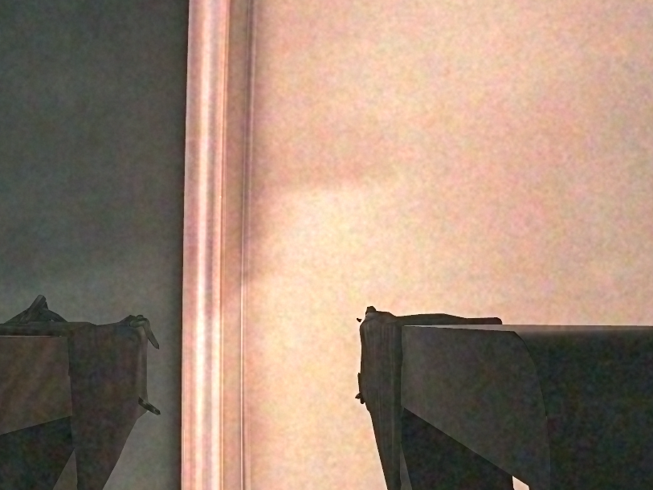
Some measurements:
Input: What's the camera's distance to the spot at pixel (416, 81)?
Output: Approx. 7.9 inches.
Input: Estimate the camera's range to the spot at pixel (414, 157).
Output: Approx. 7.8 inches.
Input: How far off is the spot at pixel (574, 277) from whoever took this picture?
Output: Approx. 8.1 inches.
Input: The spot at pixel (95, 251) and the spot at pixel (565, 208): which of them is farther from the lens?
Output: The spot at pixel (565, 208).
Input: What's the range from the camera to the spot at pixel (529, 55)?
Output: Approx. 8.3 inches.
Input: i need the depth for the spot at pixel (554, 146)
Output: Approx. 8.2 inches.
